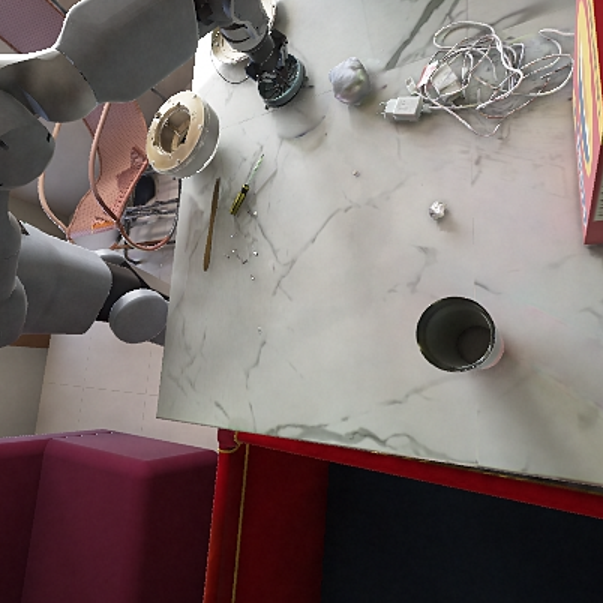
Relative to the camera, the white charger plug at (399, 107) sits at a depth of 0.71 m.
The distance of the rocking chair at (110, 128) from the white charger plug at (399, 107) is about 2.02 m.
The rocking chair at (110, 128) appears at a camera distance of 2.23 m.
The z-distance from the camera to the spot at (116, 167) is 2.26 m.
Of the spot at (132, 155) and the spot at (389, 540), the lower depth value goes to the spot at (389, 540).
The camera is separated from the spot at (519, 585) by 1.15 m.
